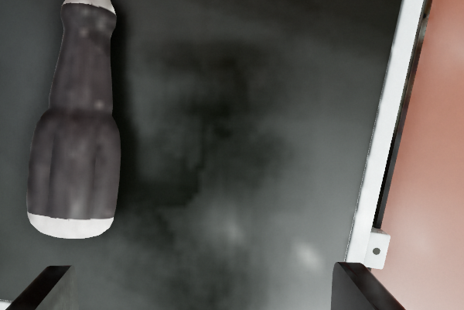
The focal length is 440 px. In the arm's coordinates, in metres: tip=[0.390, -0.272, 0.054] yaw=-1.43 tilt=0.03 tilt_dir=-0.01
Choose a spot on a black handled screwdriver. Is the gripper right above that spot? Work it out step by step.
Black handled screwdriver: pixel (63, 178)
Spot straight below the gripper: (205, 219)
Offset right in the picture ≈ -0.048 m
Offset up in the picture ≈ 0.024 m
Picture right, in the arm's axes = (cos(yaw), sin(yaw)) = (cos(-1.43), sin(-1.43)) = (0.140, -0.990)
Picture up, in the arm's axes = (-sin(yaw), cos(yaw)) = (0.990, 0.140)
Move = offset right · picture right + offset up · picture up = -0.048 · (0.140, -0.990) + 0.024 · (0.990, 0.140) = (0.017, 0.051) m
New position = tip + move = (0.390, -0.272) + (0.017, 0.051) = (0.407, -0.221) m
Distance to move = √(0.017² + 0.051²) = 0.054 m
Lined up (within 0.02 m)? 0.054 ≥ 0.02, so no
